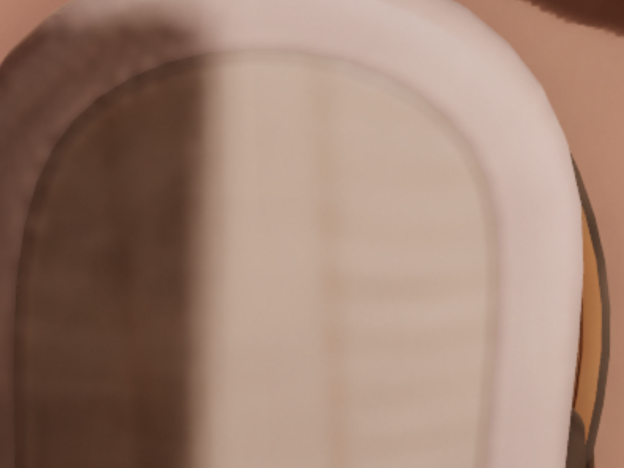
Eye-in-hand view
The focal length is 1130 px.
> Please determine how far apart the spot at (x=528, y=205) and the spot at (x=456, y=301) are. Report lengths in m.
0.009 metres
> What's the z-distance of the spot at (x=511, y=55) from the camera? Report lengths in m.
0.085 metres
> The spot at (x=265, y=189) from the spot at (x=511, y=55), distance? Report lengths in m.
0.021 metres
